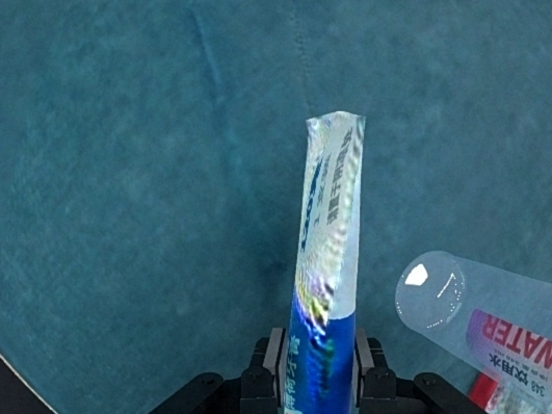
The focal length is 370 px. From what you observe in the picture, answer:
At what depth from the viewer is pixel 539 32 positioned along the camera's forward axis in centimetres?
23.8

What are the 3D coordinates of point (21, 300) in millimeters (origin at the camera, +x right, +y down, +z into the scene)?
(-169, 58, 196)

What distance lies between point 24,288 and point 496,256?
0.332 metres

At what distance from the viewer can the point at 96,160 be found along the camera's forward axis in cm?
20.0

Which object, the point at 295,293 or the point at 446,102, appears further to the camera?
the point at 446,102

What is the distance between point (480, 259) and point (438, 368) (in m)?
0.088

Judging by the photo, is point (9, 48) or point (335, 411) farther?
point (9, 48)

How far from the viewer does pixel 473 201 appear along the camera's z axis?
23.3 cm

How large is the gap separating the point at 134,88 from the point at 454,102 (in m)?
0.211

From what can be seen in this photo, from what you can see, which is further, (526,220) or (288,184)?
(526,220)

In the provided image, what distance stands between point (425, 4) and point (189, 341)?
0.281 m

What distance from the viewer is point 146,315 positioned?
0.681 ft

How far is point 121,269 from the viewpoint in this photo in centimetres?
20.5

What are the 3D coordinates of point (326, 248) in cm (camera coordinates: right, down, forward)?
(1.9, 1.5, 13.5)

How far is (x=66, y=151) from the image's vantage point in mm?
198

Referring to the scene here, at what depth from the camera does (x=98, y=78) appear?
0.650 ft

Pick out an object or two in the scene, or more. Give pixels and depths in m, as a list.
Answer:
- clear water bottle (470, 314): 0.150 m

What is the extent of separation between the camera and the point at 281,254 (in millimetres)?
217
